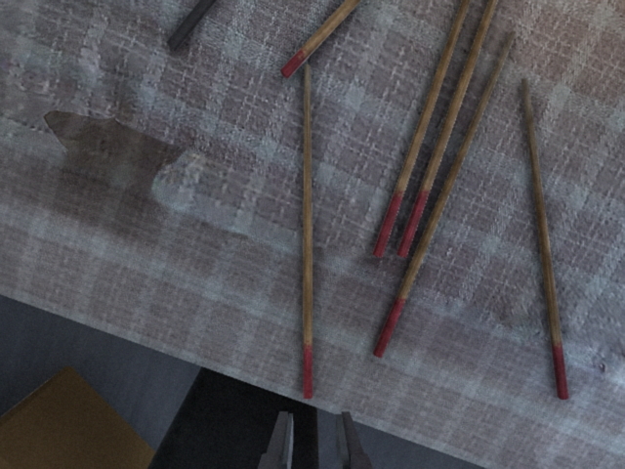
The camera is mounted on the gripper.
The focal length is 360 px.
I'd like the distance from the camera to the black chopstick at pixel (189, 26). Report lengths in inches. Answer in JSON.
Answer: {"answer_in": 8.3}
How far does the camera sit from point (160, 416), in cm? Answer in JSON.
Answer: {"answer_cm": 110.0}
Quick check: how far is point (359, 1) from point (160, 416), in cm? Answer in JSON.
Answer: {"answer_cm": 123.2}
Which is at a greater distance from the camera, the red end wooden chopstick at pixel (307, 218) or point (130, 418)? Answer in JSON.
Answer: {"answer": "point (130, 418)"}
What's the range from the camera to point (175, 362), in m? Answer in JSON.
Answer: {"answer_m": 1.067}
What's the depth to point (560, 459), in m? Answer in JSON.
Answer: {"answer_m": 0.271}
